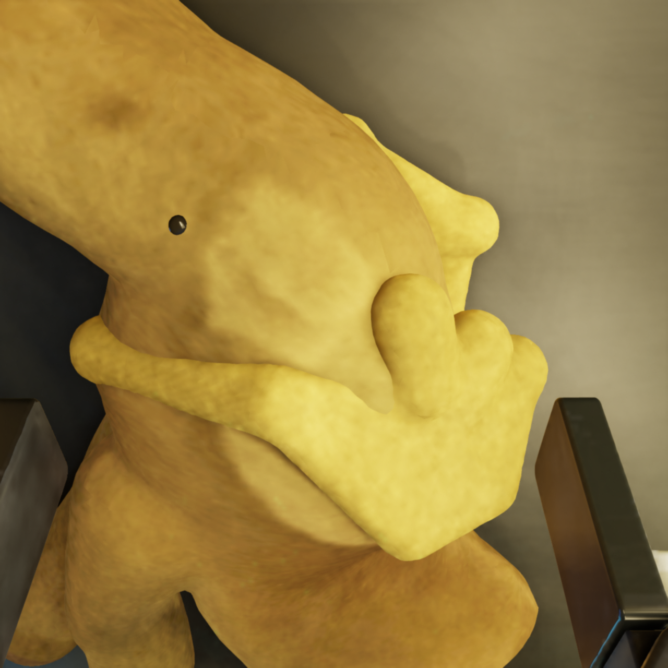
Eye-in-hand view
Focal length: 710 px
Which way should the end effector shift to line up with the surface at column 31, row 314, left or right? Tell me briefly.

Hmm, left.

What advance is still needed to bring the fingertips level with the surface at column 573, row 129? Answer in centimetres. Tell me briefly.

I'd say 4.3 cm.

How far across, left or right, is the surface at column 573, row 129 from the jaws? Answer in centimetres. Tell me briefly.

5.5 cm right, roughly.

